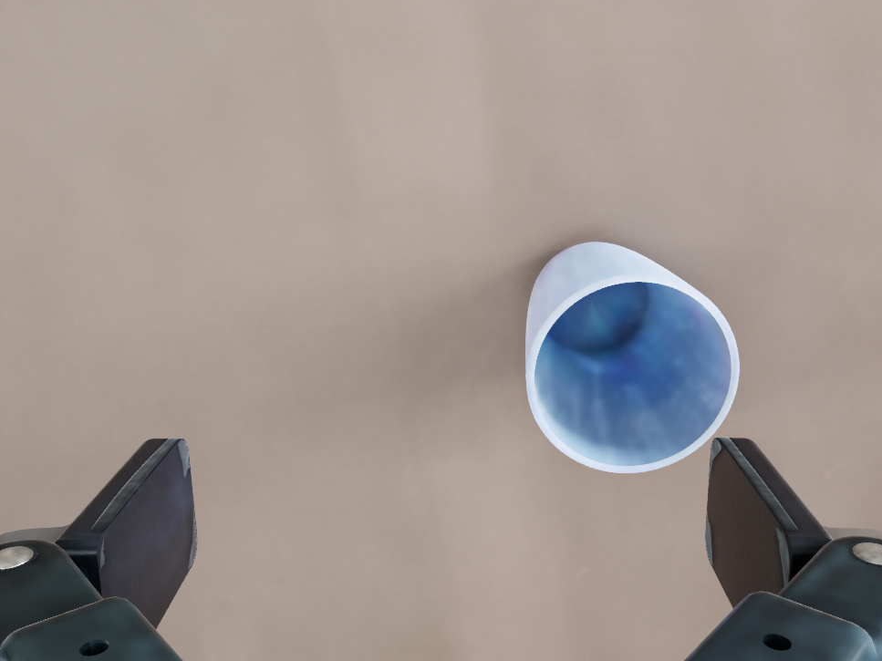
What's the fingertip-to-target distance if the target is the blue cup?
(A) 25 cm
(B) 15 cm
A
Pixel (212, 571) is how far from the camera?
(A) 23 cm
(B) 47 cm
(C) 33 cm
B
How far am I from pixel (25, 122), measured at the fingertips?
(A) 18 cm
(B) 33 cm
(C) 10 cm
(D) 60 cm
B
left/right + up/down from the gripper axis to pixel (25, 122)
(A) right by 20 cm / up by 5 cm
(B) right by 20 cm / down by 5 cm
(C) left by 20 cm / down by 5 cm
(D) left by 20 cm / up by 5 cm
D
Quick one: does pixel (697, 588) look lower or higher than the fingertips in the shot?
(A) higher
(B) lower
B
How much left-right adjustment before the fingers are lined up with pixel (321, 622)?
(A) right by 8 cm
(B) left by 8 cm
B
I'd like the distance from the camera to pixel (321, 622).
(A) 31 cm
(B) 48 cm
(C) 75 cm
B
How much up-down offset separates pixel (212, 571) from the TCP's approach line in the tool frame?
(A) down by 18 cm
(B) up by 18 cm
A
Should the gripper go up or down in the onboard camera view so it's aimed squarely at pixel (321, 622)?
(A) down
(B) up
A
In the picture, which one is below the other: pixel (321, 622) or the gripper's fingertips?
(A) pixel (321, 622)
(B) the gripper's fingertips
A
